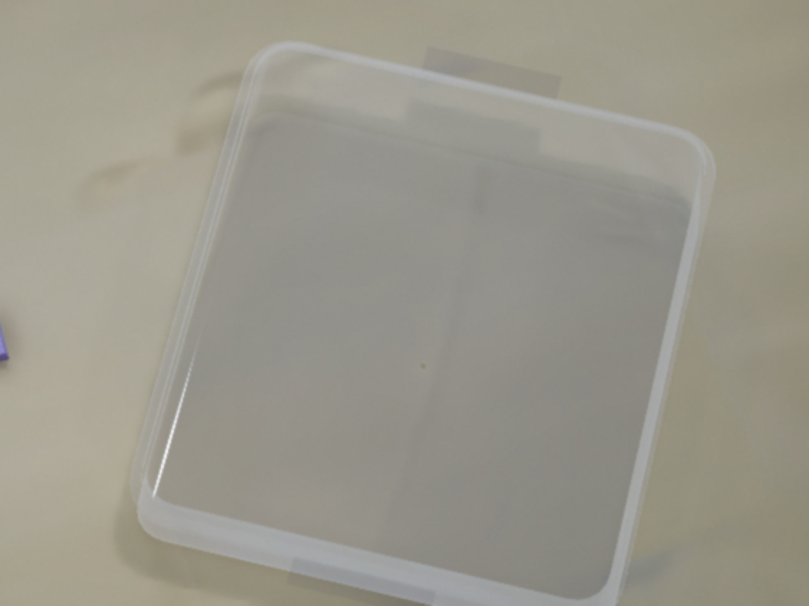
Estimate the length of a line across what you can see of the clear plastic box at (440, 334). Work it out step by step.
Real span ≈ 16.2 cm
Edges: (187, 277), (669, 386)
Span in the image = sqrt((669 - 187)^2 + (386 - 277)^2) = 494 px
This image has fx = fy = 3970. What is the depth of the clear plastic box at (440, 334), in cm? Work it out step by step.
Depth = focal length * real span / span in the image = 3970 * 16.2 / 494 = 130.2 cm
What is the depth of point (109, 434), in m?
1.250
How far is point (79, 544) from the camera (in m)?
1.233
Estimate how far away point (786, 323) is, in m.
1.270
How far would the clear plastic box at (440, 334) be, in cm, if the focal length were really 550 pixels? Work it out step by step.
Depth = focal length * real span / span in the image = 550 * 16.2 / 494 = 18.0 cm
